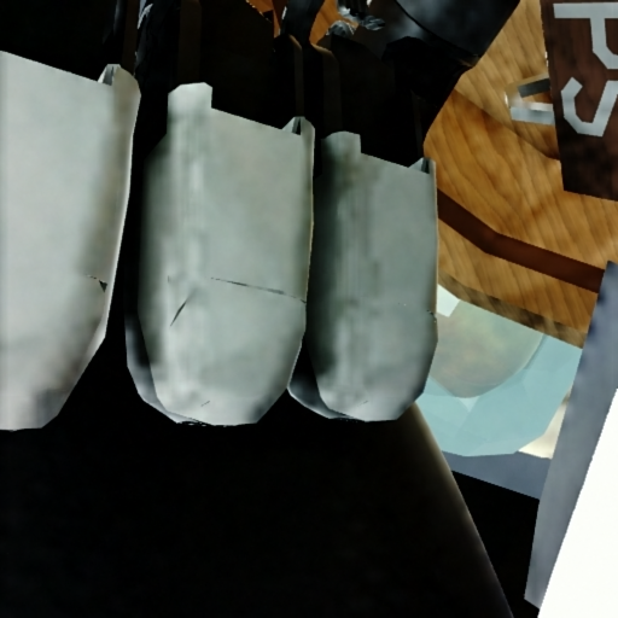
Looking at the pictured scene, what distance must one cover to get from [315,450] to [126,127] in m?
0.058

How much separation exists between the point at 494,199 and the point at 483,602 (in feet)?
0.356

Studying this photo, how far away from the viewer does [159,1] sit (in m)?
0.078

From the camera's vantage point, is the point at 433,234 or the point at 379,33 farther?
the point at 379,33

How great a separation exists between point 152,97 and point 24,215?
0.086 feet

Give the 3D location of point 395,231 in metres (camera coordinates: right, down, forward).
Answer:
(0.010, -0.009, 0.078)

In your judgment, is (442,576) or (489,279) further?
(489,279)

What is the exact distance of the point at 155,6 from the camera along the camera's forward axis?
0.262ft

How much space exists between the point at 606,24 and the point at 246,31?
55 millimetres

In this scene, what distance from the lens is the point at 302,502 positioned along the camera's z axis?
0.093 meters

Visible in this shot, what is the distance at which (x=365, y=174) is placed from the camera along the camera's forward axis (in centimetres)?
7.8

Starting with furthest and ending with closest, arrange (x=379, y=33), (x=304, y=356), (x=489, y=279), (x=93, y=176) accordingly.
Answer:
(x=489, y=279) > (x=379, y=33) > (x=304, y=356) > (x=93, y=176)

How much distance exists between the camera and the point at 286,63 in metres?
0.081

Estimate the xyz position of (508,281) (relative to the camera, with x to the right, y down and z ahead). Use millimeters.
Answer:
(48, -7, 165)

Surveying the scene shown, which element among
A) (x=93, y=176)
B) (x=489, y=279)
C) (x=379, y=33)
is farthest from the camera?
(x=489, y=279)

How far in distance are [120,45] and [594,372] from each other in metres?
0.055

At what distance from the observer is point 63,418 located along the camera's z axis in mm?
86

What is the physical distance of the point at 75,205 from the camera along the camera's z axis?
55 millimetres

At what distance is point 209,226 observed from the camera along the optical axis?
2.48 inches

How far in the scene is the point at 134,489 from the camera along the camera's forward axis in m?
0.083

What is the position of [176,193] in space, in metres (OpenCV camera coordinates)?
(-0.012, -0.011, 0.064)

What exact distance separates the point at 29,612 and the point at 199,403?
28 mm

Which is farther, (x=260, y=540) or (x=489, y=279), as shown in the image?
(x=489, y=279)
